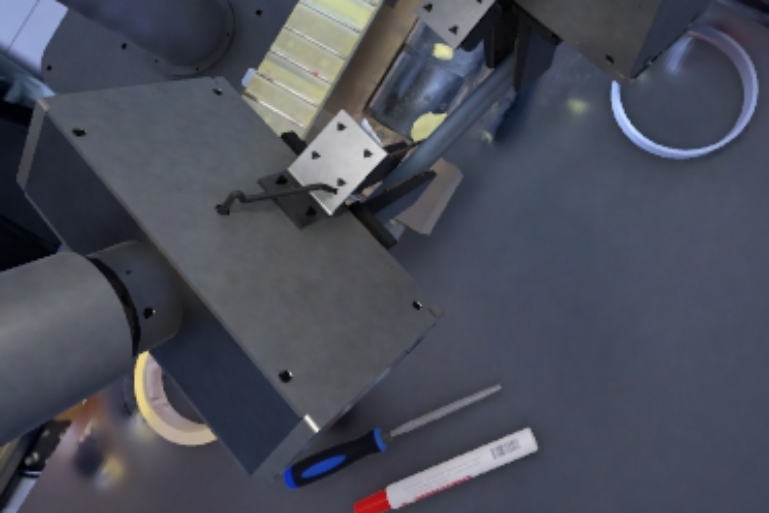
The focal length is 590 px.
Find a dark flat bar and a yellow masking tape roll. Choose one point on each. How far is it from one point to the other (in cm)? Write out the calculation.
Dark flat bar: at (443, 143), depth ≈ 33.6 cm
Yellow masking tape roll: at (143, 371), depth ≈ 48.5 cm
Gap across the image ≈ 29.5 cm
Depth gap = 48.5 - 33.6 = 14.9 cm
Distance = sqrt(gap across the image^2 + depth gap^2) = sqrt(29.5^2 + 14.9^2) = 33.0 cm
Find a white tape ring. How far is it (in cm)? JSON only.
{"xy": [724, 46], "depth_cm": 45.0}
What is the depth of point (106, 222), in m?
0.202
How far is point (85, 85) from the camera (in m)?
1.186
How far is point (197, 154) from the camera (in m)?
0.228
